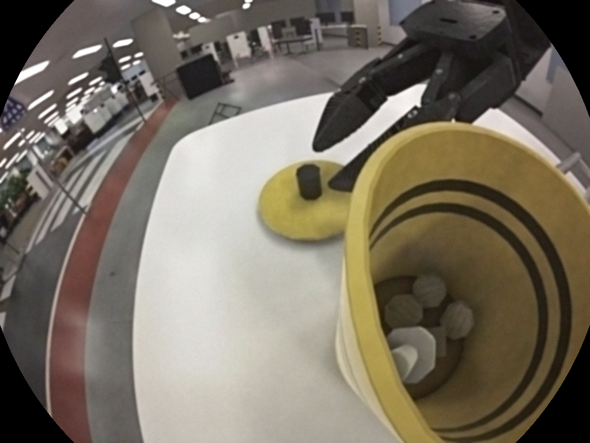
[INFO] farther from lens, the spot at x=409, y=196 or the spot at x=303, y=99: the spot at x=303, y=99
[INFO] the spot at x=450, y=245 range from camera: 8.5 centimeters
[INFO] farther object (the spot at x=288, y=421 | the spot at x=261, y=264): the spot at x=261, y=264
[INFO] the spot at x=421, y=352 distance to camera: 3.9 centimeters
